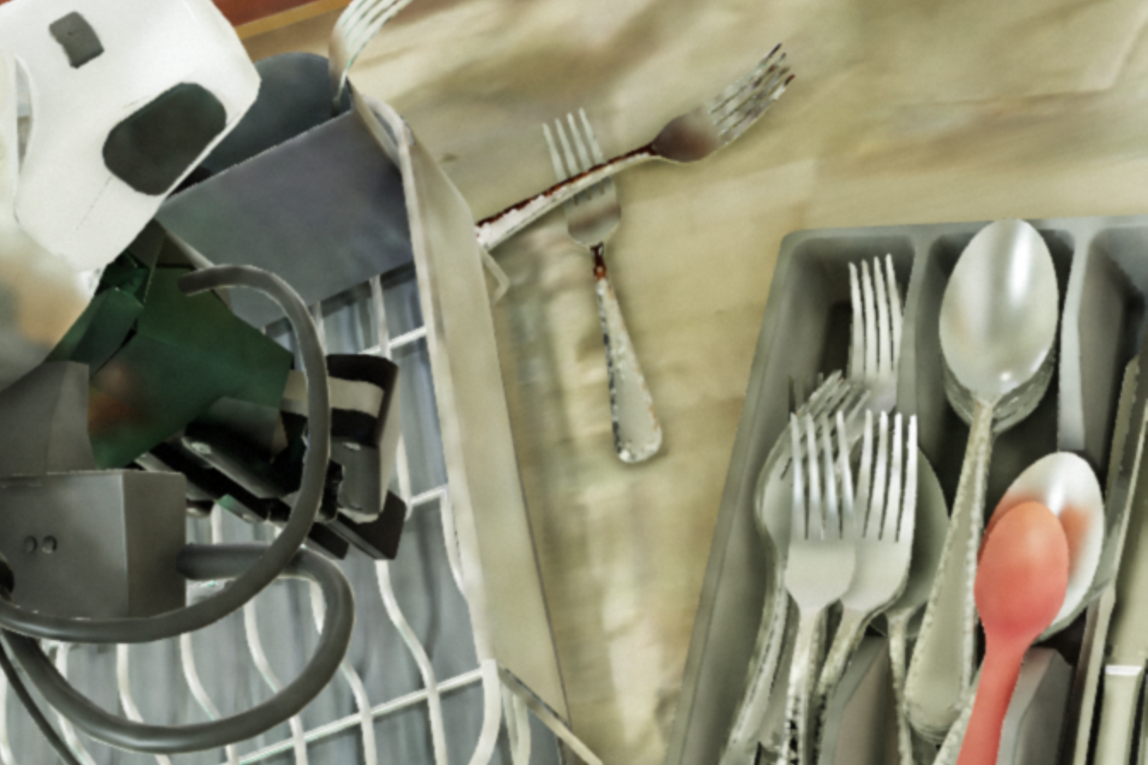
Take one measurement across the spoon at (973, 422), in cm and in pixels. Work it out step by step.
True span ≈ 19.4 cm
Edge pixels: (905, 705), (1022, 221)
Span in the image = √((1022 − 905)² + (705 − 221)²) = 498 px
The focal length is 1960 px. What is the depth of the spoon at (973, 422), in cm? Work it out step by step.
Distance = focal length × true span / span in the image = 1960 × 19.4 / 498 = 76.4 cm
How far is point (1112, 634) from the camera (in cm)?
69.7
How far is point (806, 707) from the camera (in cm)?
72.0
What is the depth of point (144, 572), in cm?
45.1
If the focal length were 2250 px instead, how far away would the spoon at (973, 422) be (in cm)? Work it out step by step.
Distance = focal length × true span / span in the image = 2250 × 19.4 / 498 = 87.7 cm
